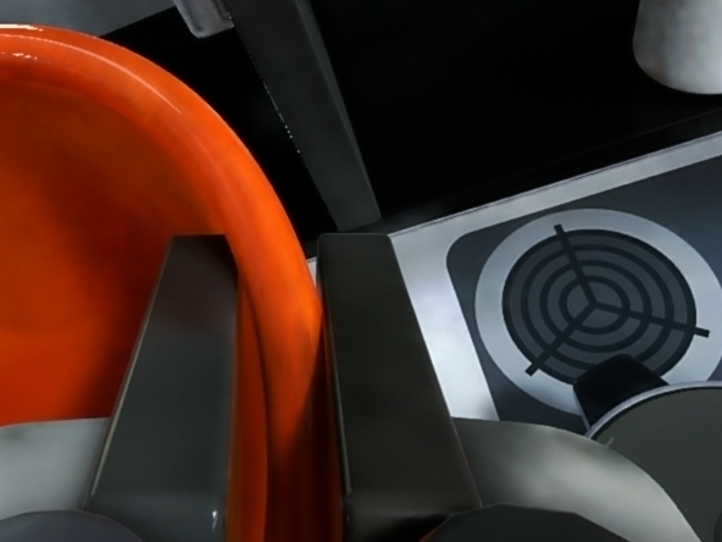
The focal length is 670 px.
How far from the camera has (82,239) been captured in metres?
0.101

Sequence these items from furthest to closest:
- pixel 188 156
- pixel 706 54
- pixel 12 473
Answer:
pixel 706 54 → pixel 188 156 → pixel 12 473

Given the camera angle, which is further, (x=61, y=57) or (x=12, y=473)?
(x=61, y=57)

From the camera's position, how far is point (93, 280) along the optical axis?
0.105 metres

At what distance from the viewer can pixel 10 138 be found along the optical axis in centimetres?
8.7

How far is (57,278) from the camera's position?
106 millimetres

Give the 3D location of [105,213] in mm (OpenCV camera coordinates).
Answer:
(-38, -8, 95)

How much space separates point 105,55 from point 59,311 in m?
0.056

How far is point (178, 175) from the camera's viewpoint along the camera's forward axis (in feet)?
0.235

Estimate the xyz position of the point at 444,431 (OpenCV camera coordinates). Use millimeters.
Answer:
(5, 9, 41)

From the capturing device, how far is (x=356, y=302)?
0.054m

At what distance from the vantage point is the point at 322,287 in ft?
0.187

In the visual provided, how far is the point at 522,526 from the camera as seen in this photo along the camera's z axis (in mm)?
32

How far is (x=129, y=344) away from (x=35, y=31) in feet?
0.174

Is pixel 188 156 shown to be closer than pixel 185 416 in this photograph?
No

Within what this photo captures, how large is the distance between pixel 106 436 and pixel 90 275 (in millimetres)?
73

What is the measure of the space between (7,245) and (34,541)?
0.088 m

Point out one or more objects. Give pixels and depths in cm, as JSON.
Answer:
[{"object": "grey pot", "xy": [622, 391], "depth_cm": 29.6}]
